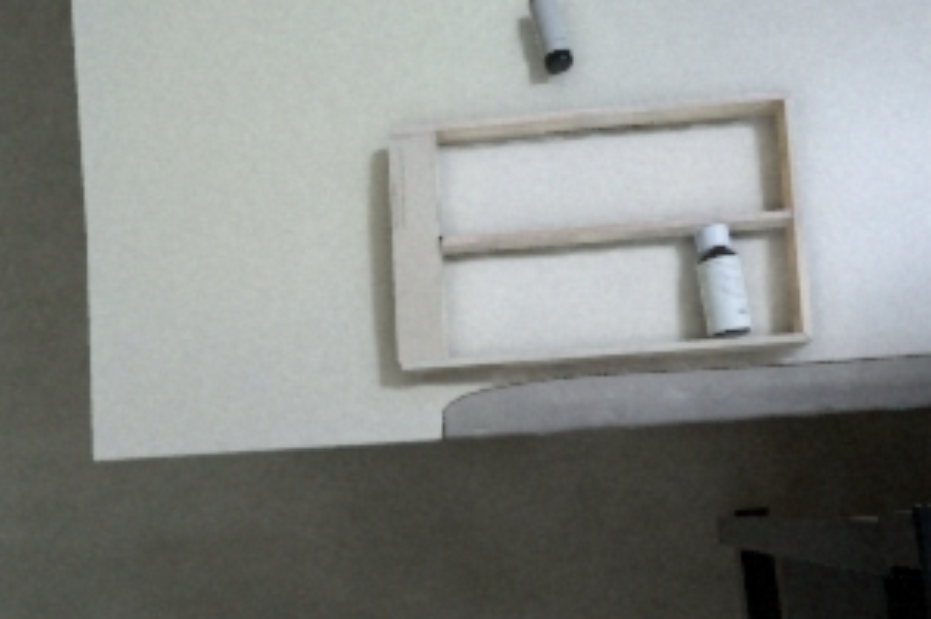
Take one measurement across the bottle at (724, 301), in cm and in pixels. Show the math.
Actual span: about 6.5 cm
Edges: (714, 246), (731, 338)
Apparent span = sqrt((731 - 714)^2 + (338 - 246)^2) = 94 px
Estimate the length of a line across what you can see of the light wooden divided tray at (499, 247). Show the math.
Actual span: about 28.5 cm
Edges: (392, 251), (802, 218)
Apparent span = sqrt((802 - 392)^2 + (251 - 218)^2) = 411 px
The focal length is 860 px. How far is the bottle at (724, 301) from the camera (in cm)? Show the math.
Depth = focal length * actual span / apparent span = 860 * 6.5 / 94 = 59.5 cm
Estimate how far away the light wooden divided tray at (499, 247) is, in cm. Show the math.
Depth = focal length * actual span / apparent span = 860 * 28.5 / 411 = 59.6 cm
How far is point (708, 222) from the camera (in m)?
0.599
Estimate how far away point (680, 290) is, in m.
0.617
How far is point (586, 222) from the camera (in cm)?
63.6
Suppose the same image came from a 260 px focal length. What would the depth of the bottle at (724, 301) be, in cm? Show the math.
Depth = focal length * actual span / apparent span = 260 * 6.5 / 94 = 18.0 cm
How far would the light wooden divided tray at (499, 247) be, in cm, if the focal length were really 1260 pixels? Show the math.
Depth = focal length * actual span / apparent span = 1260 * 28.5 / 411 = 87.4 cm
